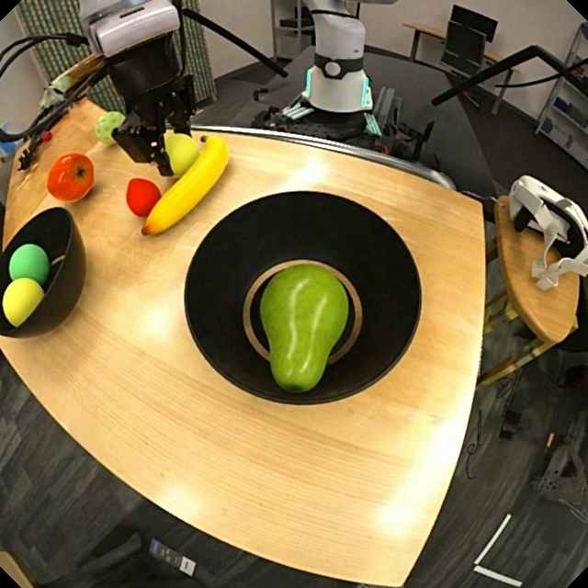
Looking at this photo, what's the depth of the yellow banana at column 167, row 212? In centimeters, please.

27.0 centimetres

From the yellow banana at column 167, row 212, how far is the goggles at column 537, row 214? In centimeters, please.

50.6 centimetres

Which lies at the greater depth: the black bowl at column 212, row 325 or the red fruit at column 66, row 170?

The red fruit

